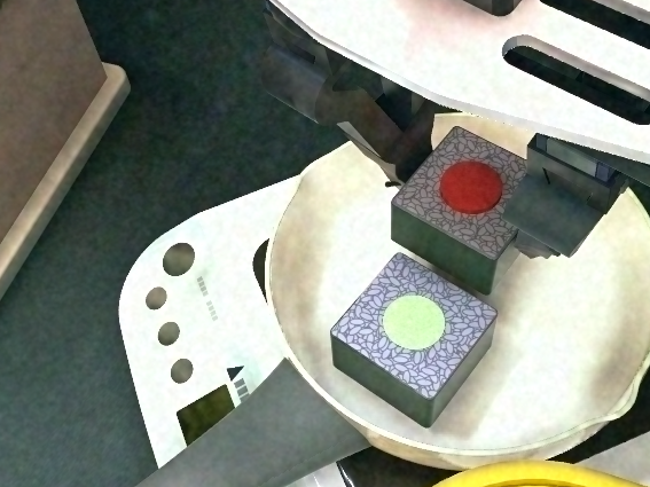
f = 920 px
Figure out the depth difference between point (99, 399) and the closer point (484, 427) 57 mm
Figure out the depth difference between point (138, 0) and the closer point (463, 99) 280 mm
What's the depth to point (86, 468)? 324 mm
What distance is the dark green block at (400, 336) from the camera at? 274 mm
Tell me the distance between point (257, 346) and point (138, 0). 222 mm
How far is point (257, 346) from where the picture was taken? 306 mm
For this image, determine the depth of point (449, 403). 286 mm
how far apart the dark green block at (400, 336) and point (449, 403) 29 mm
